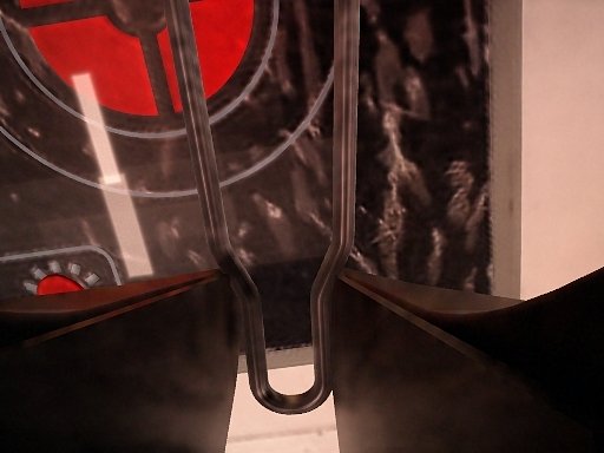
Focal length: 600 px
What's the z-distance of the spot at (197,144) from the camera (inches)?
approximately 3.1 in
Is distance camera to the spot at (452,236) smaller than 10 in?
yes
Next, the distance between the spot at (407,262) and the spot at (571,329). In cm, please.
approximately 14.2 cm
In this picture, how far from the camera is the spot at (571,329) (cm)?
approximately 1.8 cm
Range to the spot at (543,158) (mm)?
approximately 151 mm
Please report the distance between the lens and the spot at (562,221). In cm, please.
approximately 15.8 cm
